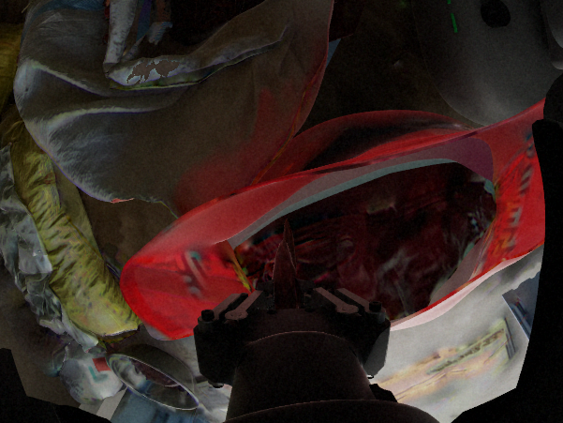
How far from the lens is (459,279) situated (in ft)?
1.40

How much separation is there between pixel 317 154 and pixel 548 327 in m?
0.38

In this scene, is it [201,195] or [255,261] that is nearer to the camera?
[201,195]

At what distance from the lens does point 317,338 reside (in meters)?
0.08

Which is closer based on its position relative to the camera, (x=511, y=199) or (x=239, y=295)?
(x=239, y=295)

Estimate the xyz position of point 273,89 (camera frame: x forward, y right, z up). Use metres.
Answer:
(0.263, -0.009, 0.128)

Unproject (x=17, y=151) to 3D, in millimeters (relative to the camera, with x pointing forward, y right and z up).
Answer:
(636, -976, 214)

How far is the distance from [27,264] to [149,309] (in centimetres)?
104.5

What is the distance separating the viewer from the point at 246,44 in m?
0.26

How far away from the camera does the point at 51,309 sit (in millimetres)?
904

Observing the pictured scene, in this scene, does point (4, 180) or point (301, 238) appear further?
point (4, 180)

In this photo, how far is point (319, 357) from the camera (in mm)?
71

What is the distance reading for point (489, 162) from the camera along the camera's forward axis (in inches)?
12.91

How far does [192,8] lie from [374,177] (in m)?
0.41

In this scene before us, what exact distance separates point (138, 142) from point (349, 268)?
321 mm

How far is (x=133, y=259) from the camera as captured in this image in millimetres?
258

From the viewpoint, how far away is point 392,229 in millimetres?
314

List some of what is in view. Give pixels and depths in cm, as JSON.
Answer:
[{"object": "metal bowl", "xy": [164, 393], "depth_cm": 150.0}]
